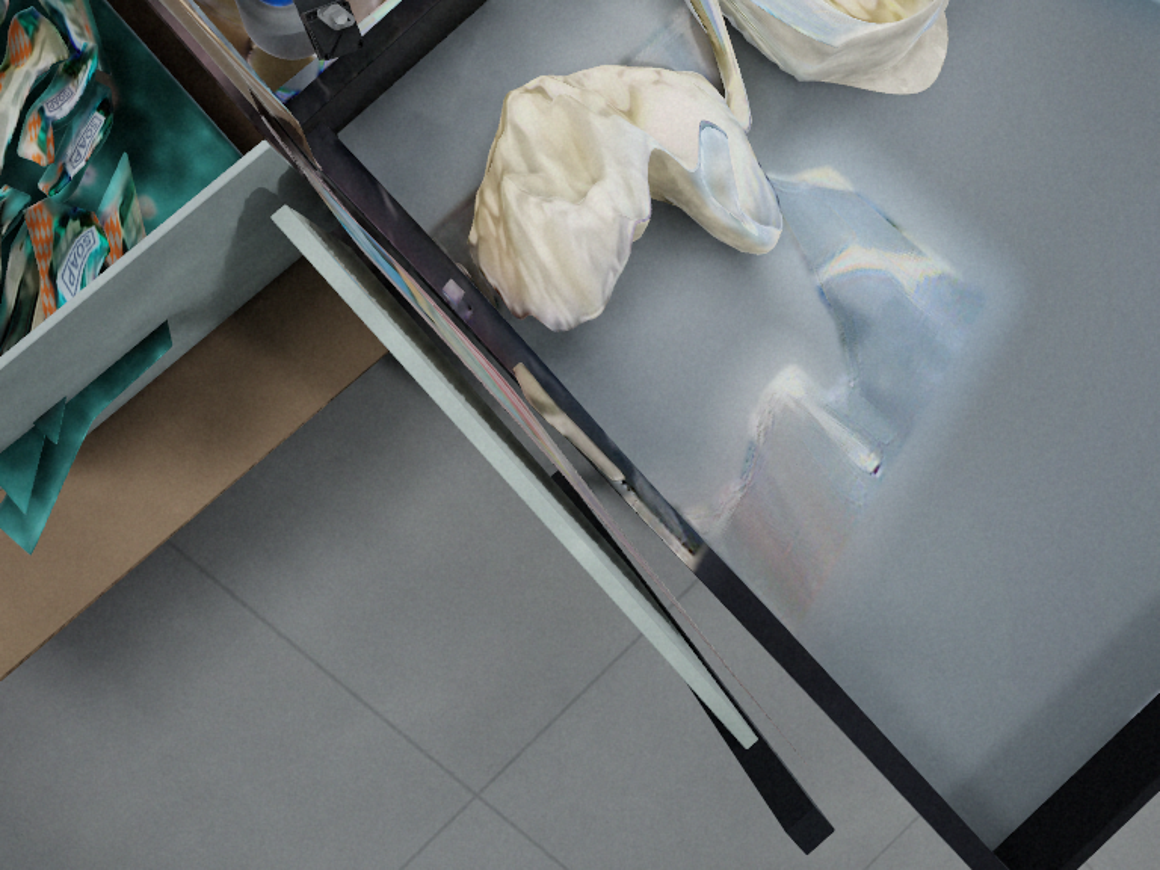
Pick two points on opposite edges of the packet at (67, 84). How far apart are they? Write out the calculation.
Actual size ≈ 8.8 cm
Opposite edges: (29, 159), (89, 43)
Size in pixels = sqrt((89 - 29)^2 + (159 - 43)^2) = 131 px
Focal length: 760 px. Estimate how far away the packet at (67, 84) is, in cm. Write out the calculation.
Distance = focal length * actual size / size in pixels = 760 * 8.8 / 131 = 51.1 cm
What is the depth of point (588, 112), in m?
0.558
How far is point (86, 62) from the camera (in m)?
0.507
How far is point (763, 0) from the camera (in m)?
0.558
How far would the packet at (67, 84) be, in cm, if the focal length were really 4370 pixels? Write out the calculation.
Distance = focal length * actual size / size in pixels = 4370 * 8.8 / 131 = 293.6 cm
